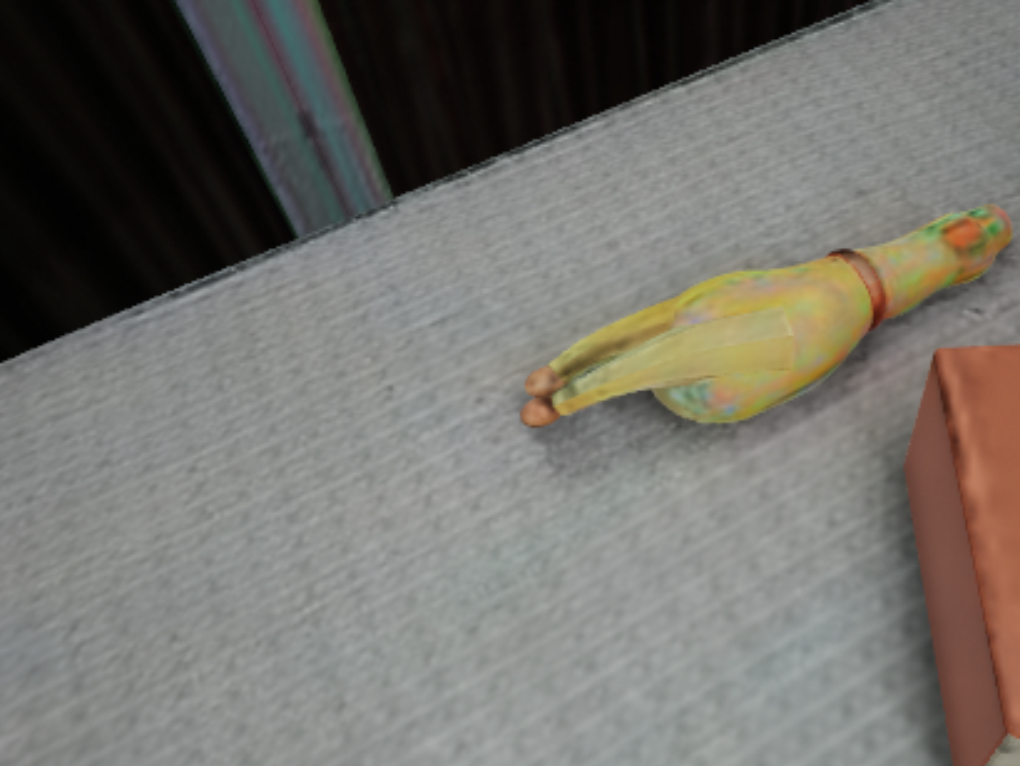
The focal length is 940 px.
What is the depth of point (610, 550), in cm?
23.4
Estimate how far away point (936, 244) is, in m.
0.262
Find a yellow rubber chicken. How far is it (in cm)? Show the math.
Location: (720, 351)
Endpoints: (744, 271), (798, 397)
Size in the image = sqrt((798 - 744)^2 + (397 - 271)^2) = 137 px
Real size ≈ 3.6 cm
Distance from the camera = focal length * real size / size in the image = 940 * 3.6 / 137 = 24.7 cm
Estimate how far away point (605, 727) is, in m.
0.209
